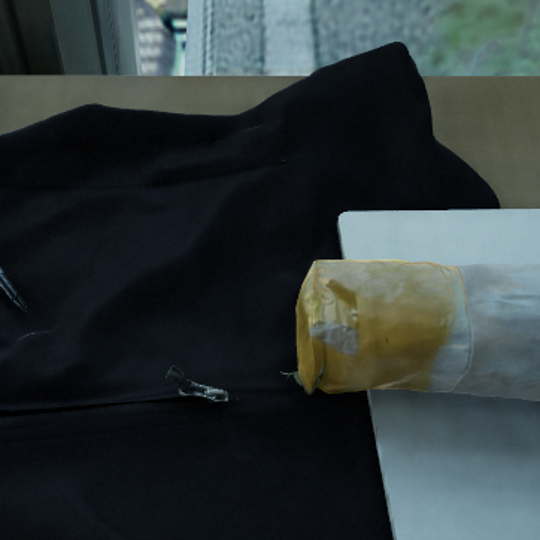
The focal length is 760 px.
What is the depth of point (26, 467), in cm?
43.3
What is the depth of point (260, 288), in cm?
49.9
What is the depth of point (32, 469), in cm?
43.3
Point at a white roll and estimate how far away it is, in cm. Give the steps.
Location: (339, 337)
Opposite edges: (430, 392), (432, 262)
Apparent size = sqrt((432 - 430)^2 + (392 - 262)^2) = 130 px
Physical size: about 7.1 cm
Distance = focal length * physical size / apparent size = 760 * 7.1 / 130 = 41.5 cm
